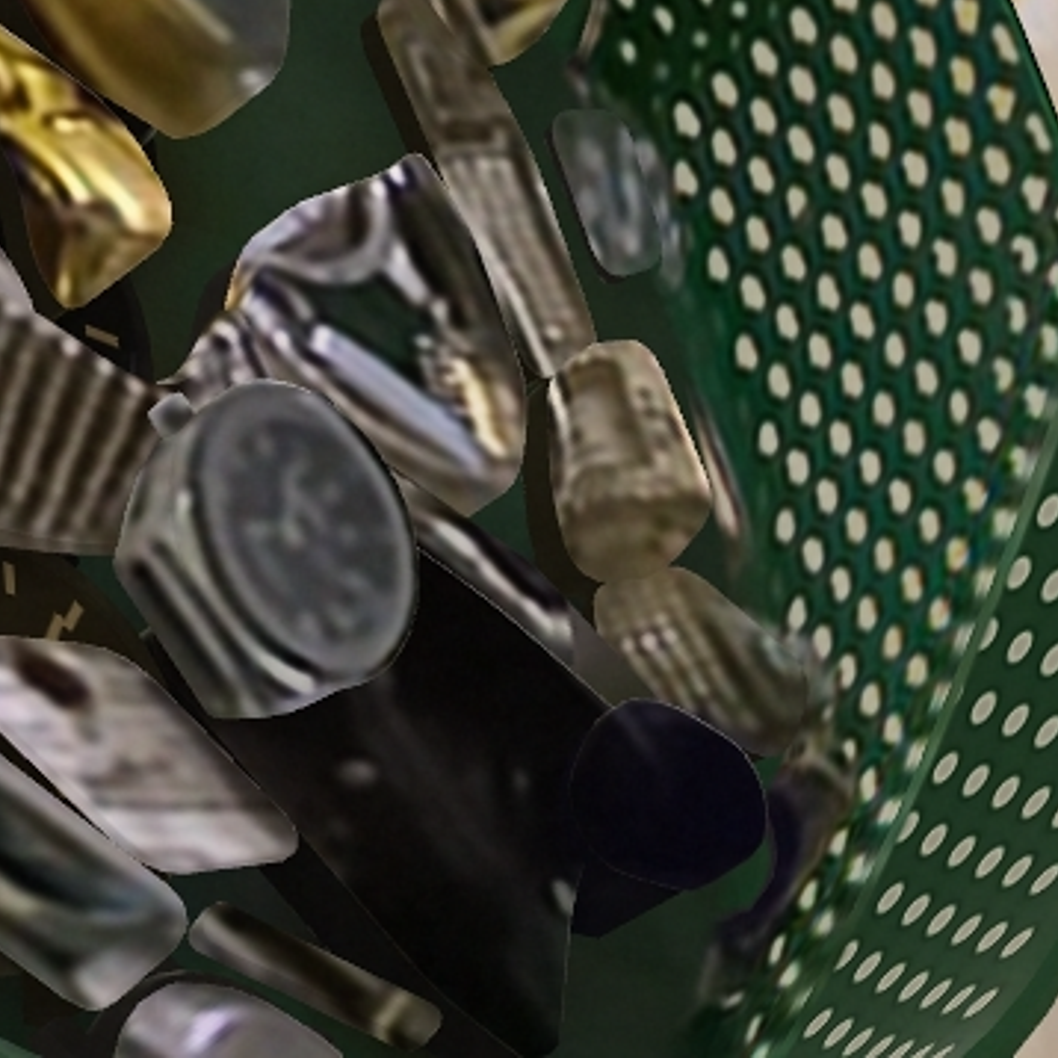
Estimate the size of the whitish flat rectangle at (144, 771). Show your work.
True size ~ 2.5 cm
Opposite edges: (4, 635), (241, 865)
Size in the image = sqrt((241 - 4)**2 + (865 - 635)**2) = 330 px
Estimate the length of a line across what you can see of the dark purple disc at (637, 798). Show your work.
True size ~ 1.6 cm
Opposite edges: (599, 718), (682, 890)
Size in the image = sqrt((682 - 599)**2 + (890 - 718)**2) = 191 px
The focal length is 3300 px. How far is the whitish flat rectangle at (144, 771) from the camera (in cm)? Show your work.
Distance = focal length * true size / size in the image = 3300 * 2.5 / 330 = 25.0 cm
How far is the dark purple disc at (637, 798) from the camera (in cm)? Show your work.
Distance = focal length * true size / size in the image = 3300 * 1.6 / 191 = 27.6 cm
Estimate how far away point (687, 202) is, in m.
0.359
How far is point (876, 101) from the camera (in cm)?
33.7
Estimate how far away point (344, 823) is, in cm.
26.1
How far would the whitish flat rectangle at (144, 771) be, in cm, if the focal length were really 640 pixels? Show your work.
Distance = focal length * true size / size in the image = 640 * 2.5 / 330 = 4.8 cm
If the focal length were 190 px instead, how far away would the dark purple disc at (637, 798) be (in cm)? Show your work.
Distance = focal length * true size / size in the image = 190 * 1.6 / 191 = 1.6 cm
